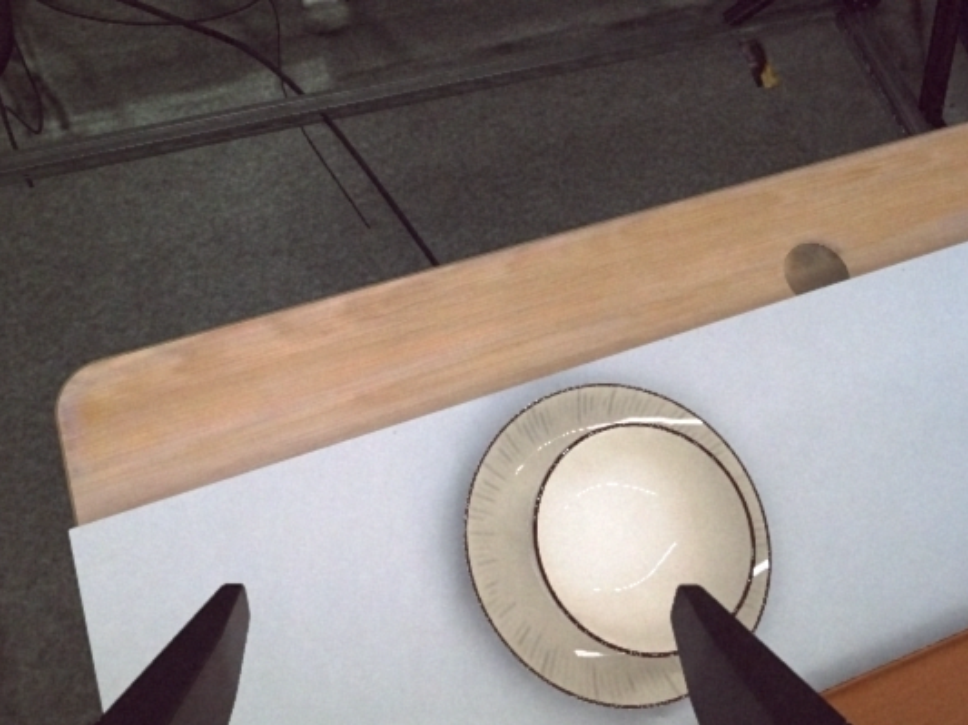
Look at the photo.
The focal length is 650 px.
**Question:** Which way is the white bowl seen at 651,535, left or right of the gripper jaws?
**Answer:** right

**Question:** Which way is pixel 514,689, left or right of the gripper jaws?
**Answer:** right

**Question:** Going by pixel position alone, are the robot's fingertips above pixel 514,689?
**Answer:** yes

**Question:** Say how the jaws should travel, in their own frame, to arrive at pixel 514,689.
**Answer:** right by 4.5 cm; down by 24.0 cm; forward by 14.6 cm

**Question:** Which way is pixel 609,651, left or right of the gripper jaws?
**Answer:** right

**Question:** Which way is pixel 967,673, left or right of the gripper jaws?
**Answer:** right

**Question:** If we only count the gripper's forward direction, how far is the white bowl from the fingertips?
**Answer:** 19.9 cm

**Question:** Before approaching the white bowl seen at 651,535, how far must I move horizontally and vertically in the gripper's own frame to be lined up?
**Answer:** right by 12.8 cm; down by 17.1 cm

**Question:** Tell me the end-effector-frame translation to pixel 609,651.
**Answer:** right by 9.8 cm; down by 21.9 cm; forward by 15.5 cm

